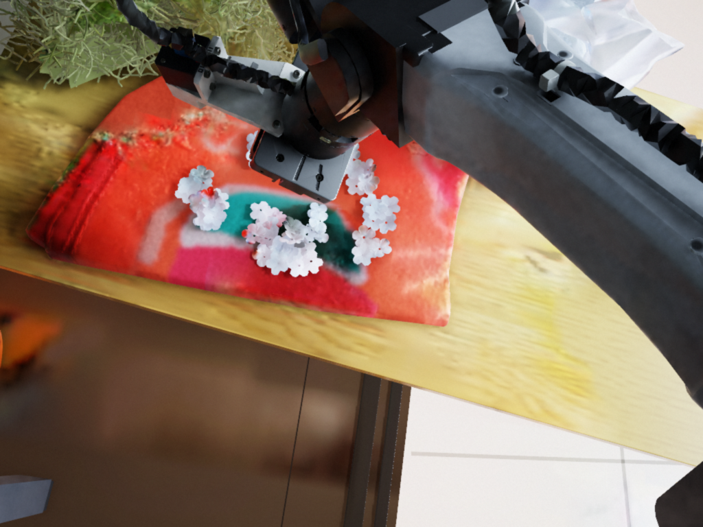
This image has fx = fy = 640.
- Please report the distance between the lens and point x=461, y=119. Use centimeters.
= 25.8
- Depth estimate for point x=538, y=370, please. Use centimeters.
= 60.9
- How far is point x=88, y=108 from where the picture was taken (centimeters)?
= 63.4
- Camera-to-point x=479, y=147 range (centimeters)?
= 25.9
- Depth of point x=625, y=84 from the viewer (centimeters)?
= 52.0
- I need the actual distance from point x=579, y=369 to point x=88, y=108, not the on-screen one. Use centimeters.
= 54.5
